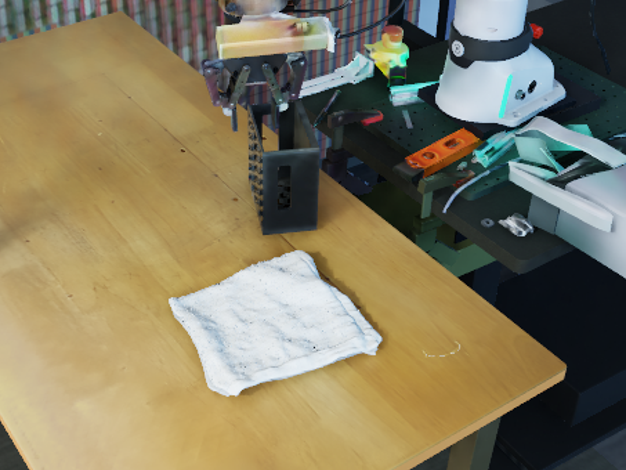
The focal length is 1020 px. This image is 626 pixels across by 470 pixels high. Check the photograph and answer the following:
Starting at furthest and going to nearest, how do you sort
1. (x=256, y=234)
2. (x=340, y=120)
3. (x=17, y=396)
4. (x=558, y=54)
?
1. (x=558, y=54)
2. (x=340, y=120)
3. (x=256, y=234)
4. (x=17, y=396)

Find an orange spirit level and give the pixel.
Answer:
(409,165)

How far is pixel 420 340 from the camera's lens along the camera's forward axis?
1261 millimetres

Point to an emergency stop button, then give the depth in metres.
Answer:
(384,55), 1.825 metres

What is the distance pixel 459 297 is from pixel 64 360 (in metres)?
0.507

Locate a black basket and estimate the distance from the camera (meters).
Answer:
(297, 156), 1.353 meters

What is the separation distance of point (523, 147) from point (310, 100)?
0.407 meters

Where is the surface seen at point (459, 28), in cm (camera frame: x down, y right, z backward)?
(-32.8, 23.2, -163.1)

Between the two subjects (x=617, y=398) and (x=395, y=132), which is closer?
(x=395, y=132)

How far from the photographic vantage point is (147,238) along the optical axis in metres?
1.410

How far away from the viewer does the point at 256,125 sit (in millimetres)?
1398

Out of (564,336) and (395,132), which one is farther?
(564,336)

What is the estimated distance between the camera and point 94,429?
1.128 m

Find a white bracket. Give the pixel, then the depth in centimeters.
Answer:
(351,71), 190.1 centimeters

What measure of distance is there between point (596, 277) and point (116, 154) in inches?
49.93

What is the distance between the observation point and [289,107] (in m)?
1.455

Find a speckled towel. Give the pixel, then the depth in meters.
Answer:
(249, 344), 1.226 meters

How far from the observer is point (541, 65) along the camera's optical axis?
1695 millimetres

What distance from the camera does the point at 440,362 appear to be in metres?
1.231

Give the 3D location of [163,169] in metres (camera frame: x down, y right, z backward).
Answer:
(-0.101, -0.229, -1.549)

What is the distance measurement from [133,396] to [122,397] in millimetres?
13

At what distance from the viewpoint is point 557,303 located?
2.303m
